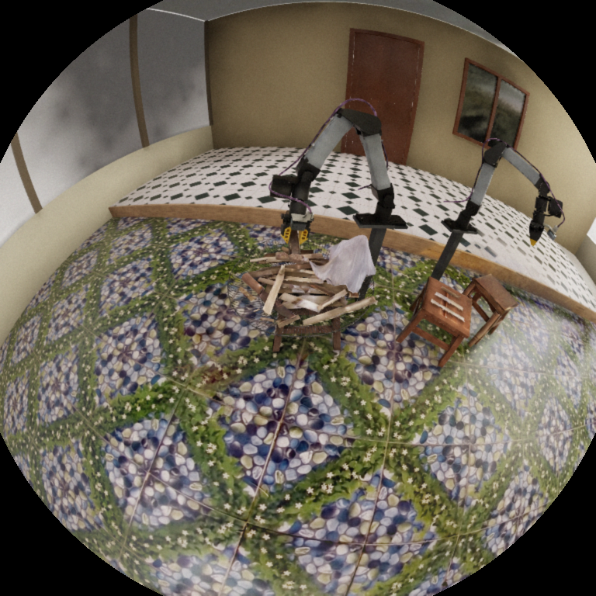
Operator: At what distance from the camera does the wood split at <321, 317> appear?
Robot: 693 millimetres
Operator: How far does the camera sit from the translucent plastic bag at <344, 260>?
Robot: 741 millimetres
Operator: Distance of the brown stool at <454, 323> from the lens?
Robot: 727 millimetres
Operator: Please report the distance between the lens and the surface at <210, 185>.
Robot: 1882 millimetres
